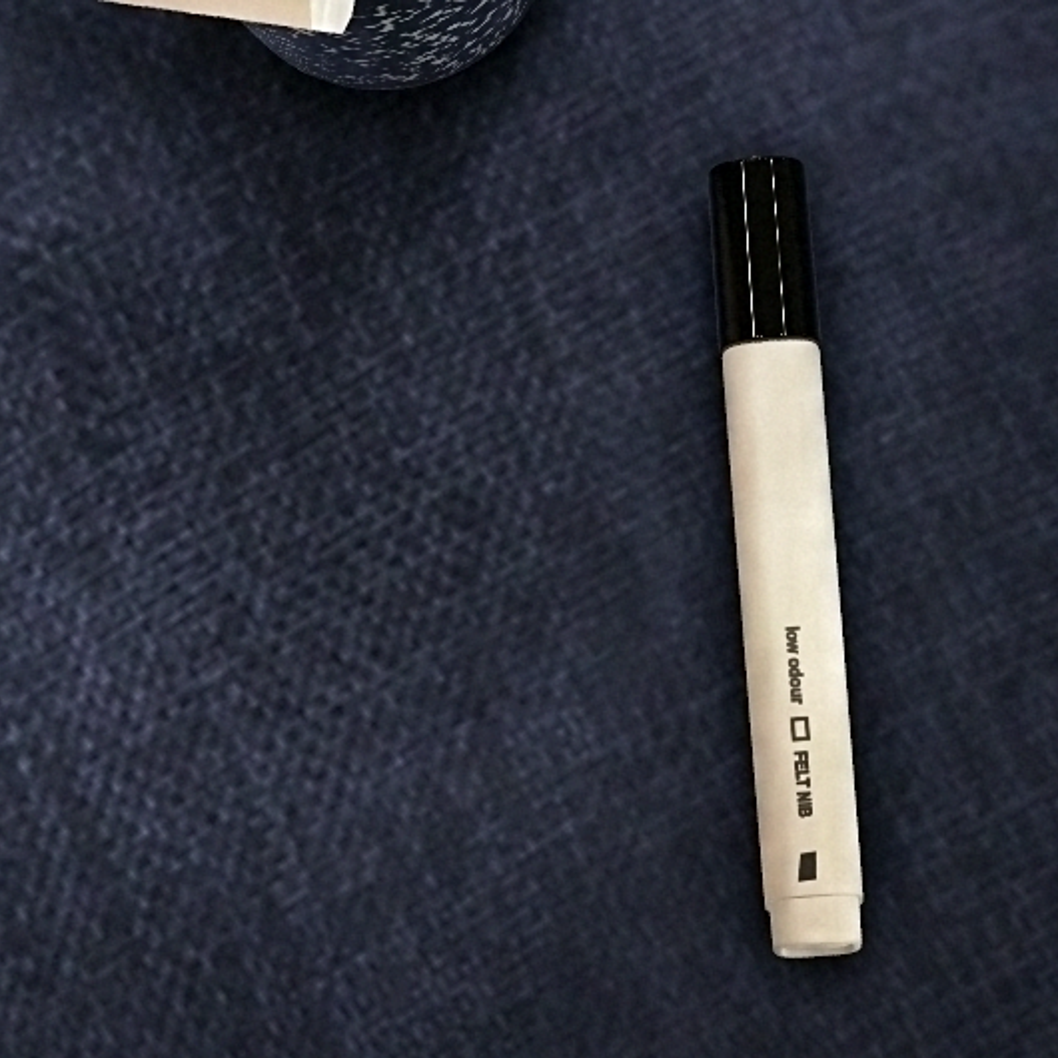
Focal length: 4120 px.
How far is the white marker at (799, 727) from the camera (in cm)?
72.1
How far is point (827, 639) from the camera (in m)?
0.708
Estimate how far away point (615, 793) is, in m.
0.723
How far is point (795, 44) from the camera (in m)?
0.752
